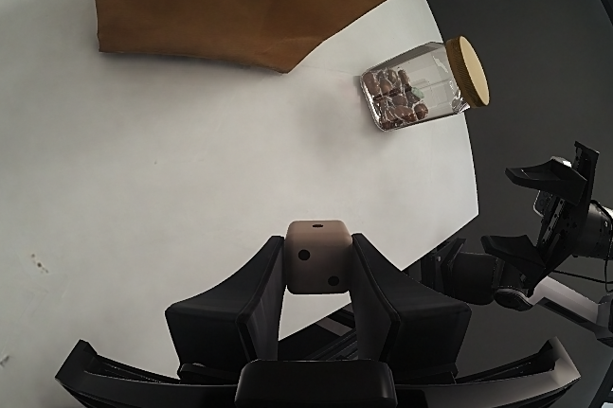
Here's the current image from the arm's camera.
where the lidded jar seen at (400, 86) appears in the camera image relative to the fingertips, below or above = Above
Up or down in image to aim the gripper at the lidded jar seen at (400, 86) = Up
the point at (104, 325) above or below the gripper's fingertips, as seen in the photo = Below
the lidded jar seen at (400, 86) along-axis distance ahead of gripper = 23.0 cm
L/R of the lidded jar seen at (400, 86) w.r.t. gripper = Right
